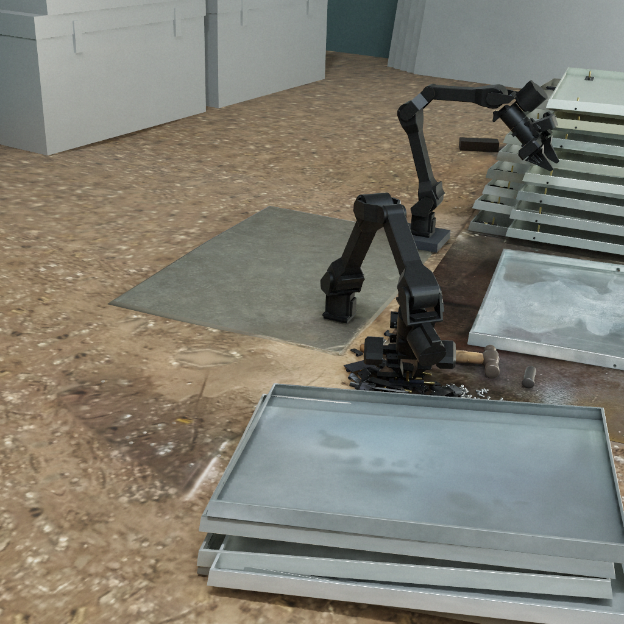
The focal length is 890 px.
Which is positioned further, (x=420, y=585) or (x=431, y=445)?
(x=431, y=445)

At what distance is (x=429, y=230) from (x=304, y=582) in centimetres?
156.3

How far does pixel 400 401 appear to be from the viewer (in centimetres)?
166.8

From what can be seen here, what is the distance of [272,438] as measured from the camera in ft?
5.14

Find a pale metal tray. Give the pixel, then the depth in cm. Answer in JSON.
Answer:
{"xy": [604, 88], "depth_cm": 288.7}

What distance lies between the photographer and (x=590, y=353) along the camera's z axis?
201.3 cm

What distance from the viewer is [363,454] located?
4.957 ft

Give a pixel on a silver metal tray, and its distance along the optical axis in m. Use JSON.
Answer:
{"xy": [588, 295], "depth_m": 2.378}

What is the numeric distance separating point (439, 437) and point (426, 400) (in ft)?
0.37

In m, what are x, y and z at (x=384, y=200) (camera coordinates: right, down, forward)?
(0.150, -0.232, 1.852)

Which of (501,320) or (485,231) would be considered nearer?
(501,320)

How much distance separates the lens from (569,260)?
100.73 inches

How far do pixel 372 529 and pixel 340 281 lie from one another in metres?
0.83

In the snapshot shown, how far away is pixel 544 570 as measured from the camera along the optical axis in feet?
4.15

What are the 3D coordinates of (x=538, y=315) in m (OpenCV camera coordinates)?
(0.571, 0.010, 2.248)

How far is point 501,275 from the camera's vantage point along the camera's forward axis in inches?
98.04

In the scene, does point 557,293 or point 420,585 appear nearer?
point 420,585

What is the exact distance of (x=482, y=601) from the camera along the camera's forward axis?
1.25 meters

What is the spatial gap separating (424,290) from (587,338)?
640 mm
